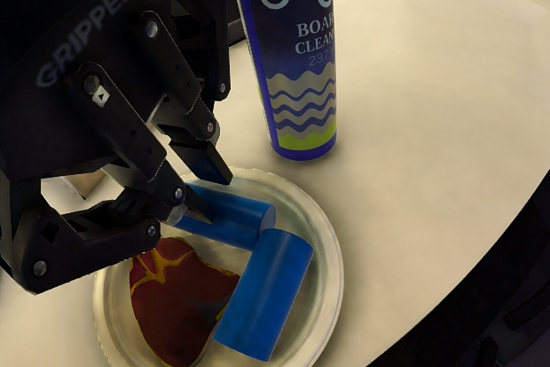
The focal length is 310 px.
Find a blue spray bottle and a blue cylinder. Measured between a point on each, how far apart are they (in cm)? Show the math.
Blue spray bottle: pixel (302, 45), depth ~ 13.7 cm
Blue cylinder: pixel (268, 302), depth ~ 13.0 cm
Offset across the image ~ 12.4 cm
Depth offset = 13.7 - 13.0 = 0.7 cm
Total distance = sqrt(offset across the image**2 + depth offset**2) = sqrt(12.4**2 + 0.7**2) = 12.4 cm
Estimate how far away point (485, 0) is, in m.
0.384
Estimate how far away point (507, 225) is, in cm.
16.2
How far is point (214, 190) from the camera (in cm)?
17.3
